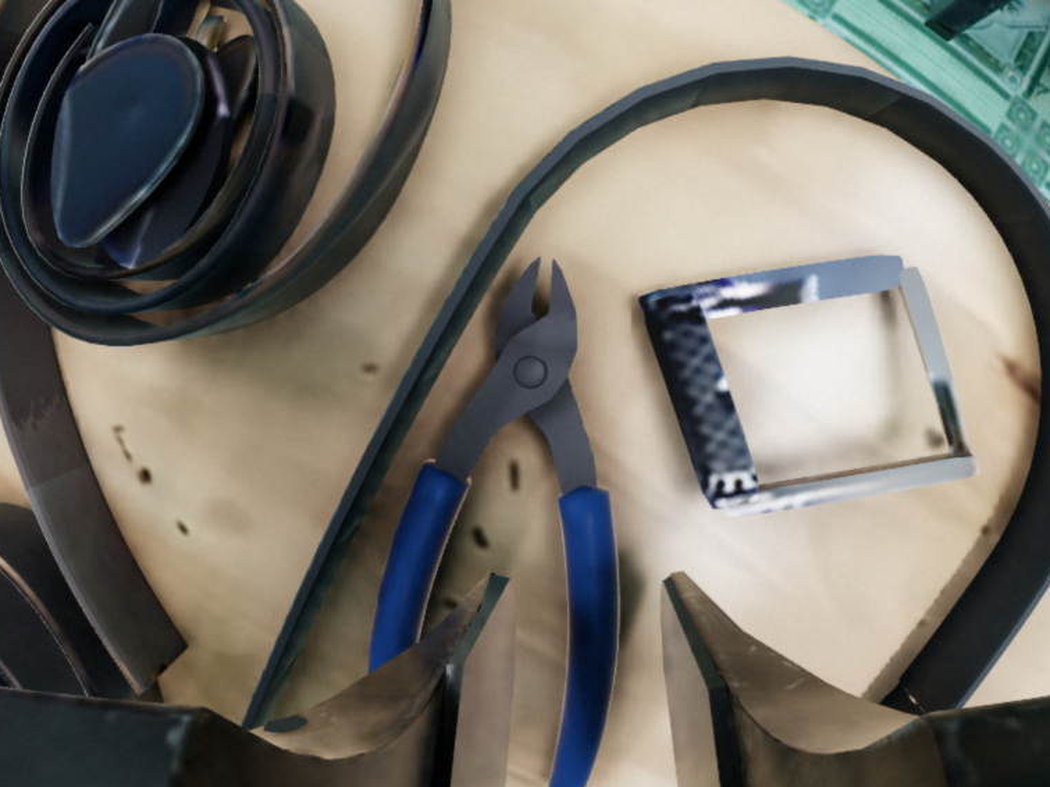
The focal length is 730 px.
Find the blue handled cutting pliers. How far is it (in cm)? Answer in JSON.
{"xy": [522, 351], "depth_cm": 14.2}
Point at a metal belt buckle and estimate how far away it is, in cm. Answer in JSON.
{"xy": [723, 449], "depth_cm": 14.4}
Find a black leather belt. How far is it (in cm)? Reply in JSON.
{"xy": [963, 630], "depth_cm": 16.0}
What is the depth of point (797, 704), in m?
0.077
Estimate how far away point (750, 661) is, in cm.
9.3
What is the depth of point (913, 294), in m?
0.138
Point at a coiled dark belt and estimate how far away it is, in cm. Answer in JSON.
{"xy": [15, 191], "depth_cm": 11.9}
